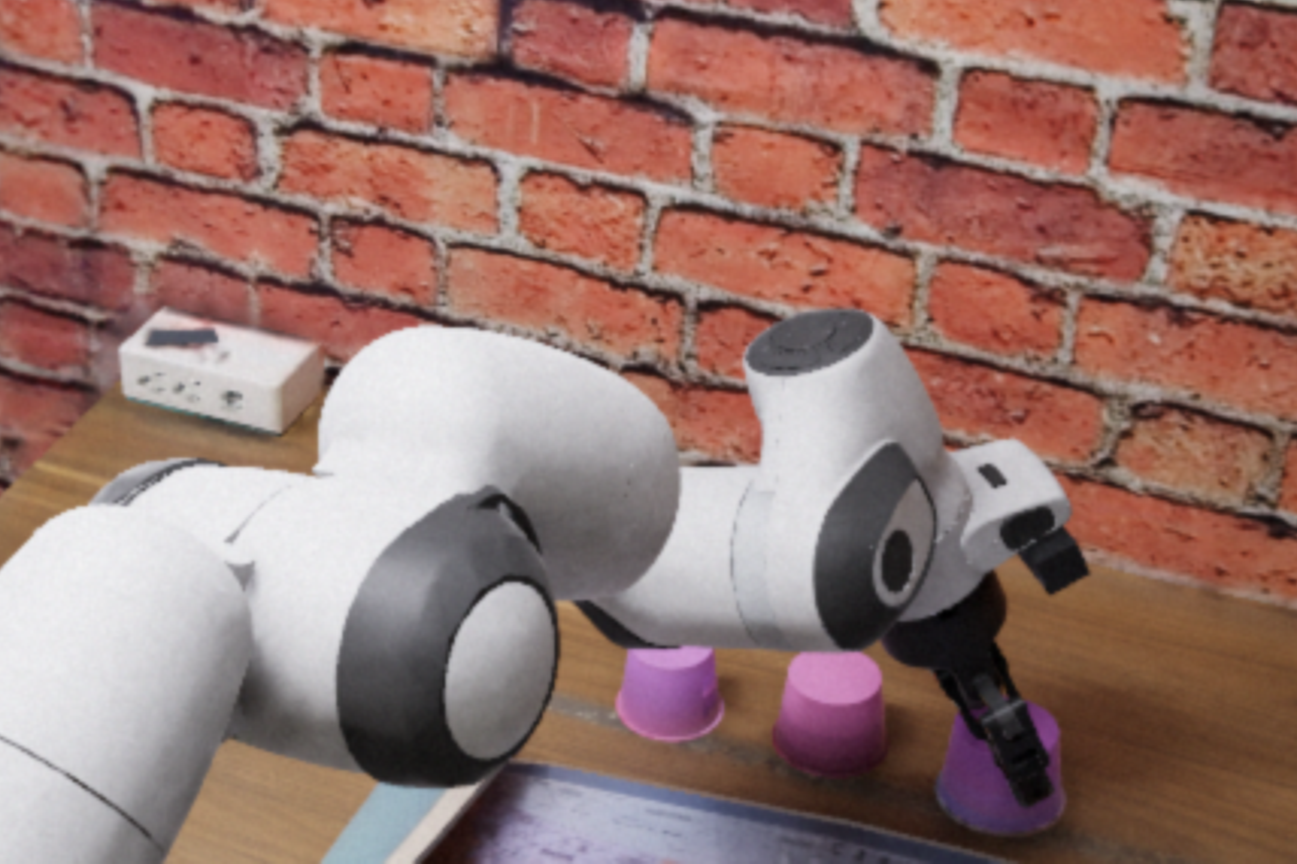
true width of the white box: 0.08 metres.
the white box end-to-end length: 0.15 metres.
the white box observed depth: 1.88 metres.
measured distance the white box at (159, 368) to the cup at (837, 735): 0.61 metres.
